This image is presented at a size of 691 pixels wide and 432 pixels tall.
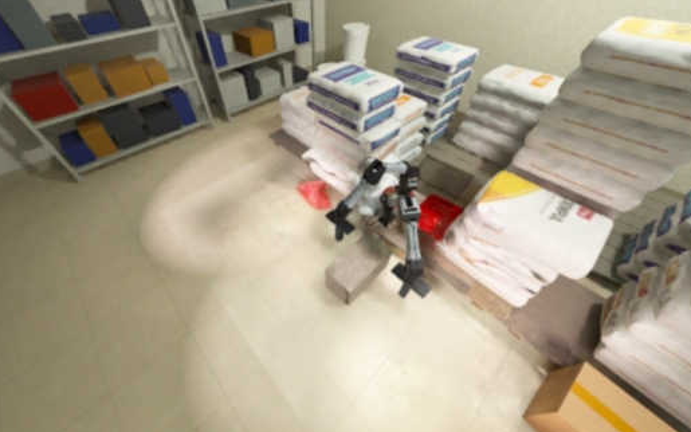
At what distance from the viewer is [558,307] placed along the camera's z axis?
5.133 ft

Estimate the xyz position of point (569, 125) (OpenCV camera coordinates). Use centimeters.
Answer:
(95.6, -40.4, 125.3)

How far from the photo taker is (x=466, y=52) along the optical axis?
1.996m

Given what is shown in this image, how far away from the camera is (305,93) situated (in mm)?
2302

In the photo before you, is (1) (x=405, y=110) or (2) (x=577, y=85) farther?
(1) (x=405, y=110)

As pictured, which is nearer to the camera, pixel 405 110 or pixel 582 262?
pixel 582 262

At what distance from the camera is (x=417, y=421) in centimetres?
125.7

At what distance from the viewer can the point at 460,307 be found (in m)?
1.615

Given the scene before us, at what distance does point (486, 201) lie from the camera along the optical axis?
1.330 meters

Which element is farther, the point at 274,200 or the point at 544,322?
the point at 274,200

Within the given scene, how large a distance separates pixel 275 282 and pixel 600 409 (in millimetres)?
1497

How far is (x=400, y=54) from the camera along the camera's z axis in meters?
2.116

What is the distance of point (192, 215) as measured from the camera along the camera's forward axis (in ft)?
6.173

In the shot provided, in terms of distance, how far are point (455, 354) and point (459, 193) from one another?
1142 mm

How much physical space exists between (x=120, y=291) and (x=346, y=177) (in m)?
1.639

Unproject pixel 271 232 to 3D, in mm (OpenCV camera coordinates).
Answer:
(-563, 116, 1838)

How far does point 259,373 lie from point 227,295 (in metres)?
0.476
